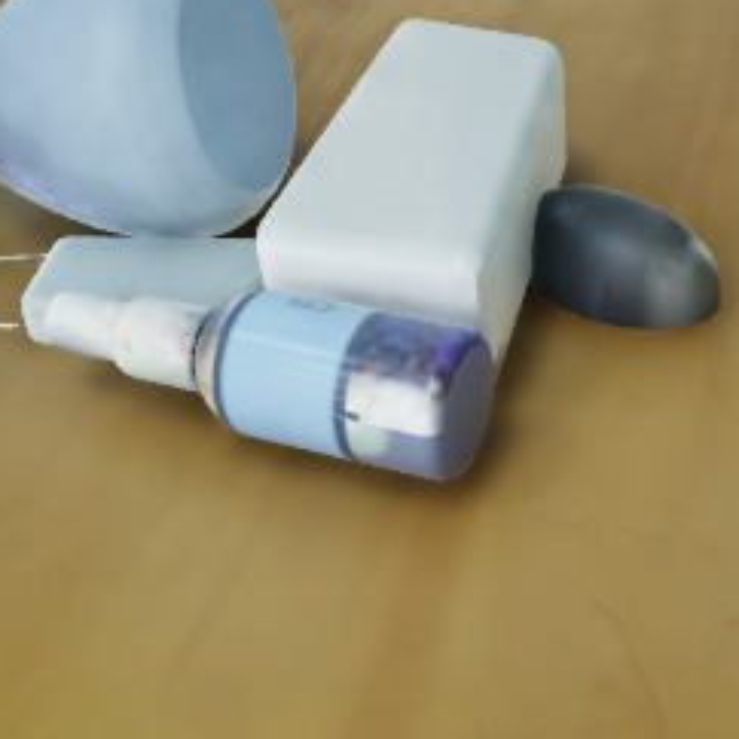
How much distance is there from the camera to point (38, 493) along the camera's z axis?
0.365 meters

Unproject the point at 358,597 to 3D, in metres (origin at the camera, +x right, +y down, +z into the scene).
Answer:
(-0.002, 0.052, 0.322)

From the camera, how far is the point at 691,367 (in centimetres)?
37.5

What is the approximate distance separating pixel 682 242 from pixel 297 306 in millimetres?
111

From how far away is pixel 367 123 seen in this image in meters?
0.409

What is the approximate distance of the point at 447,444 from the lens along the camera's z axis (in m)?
0.334

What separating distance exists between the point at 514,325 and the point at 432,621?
0.109 m

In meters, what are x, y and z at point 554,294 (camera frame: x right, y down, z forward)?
(0.053, -0.021, 0.403)

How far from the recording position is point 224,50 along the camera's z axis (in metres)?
0.421

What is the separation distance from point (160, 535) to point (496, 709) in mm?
100

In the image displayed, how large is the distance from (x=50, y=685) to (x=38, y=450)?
84mm

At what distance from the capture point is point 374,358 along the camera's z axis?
33.5 centimetres

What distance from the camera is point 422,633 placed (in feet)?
1.021

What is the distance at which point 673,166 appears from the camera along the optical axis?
18.06 inches
